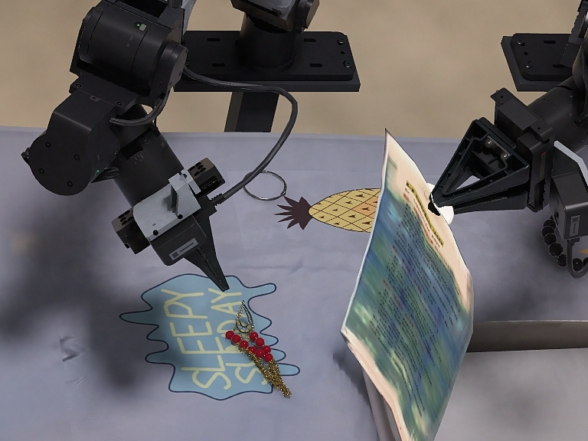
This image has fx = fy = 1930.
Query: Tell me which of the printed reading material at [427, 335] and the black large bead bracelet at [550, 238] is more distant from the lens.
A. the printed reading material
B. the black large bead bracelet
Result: B.
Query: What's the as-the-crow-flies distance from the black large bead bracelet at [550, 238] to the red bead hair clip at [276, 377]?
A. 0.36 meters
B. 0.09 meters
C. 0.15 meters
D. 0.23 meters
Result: A.
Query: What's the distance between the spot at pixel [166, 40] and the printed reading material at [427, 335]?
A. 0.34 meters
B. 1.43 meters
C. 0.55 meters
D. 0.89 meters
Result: A.
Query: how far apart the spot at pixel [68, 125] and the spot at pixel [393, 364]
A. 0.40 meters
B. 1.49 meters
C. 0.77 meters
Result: A.
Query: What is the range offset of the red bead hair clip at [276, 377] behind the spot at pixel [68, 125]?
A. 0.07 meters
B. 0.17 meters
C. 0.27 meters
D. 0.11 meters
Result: C.
